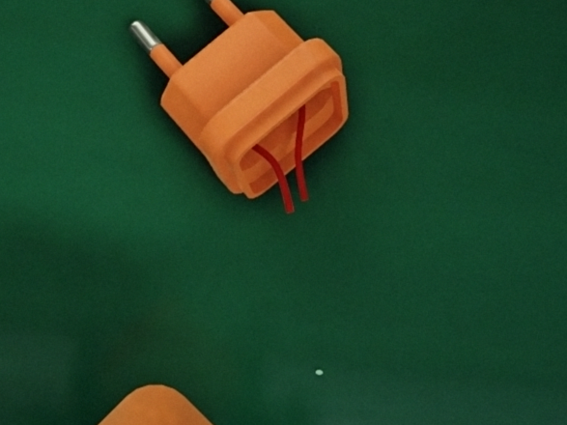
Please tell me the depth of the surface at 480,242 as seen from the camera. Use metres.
Approximately 0.196 metres.
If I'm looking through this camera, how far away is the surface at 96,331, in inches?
I'd estimate 7.3 inches.
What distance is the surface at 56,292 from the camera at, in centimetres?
18.5 centimetres or so.
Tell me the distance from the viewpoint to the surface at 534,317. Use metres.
0.198 metres.
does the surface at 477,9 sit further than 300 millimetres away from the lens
No
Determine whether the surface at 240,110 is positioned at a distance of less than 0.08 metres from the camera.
No
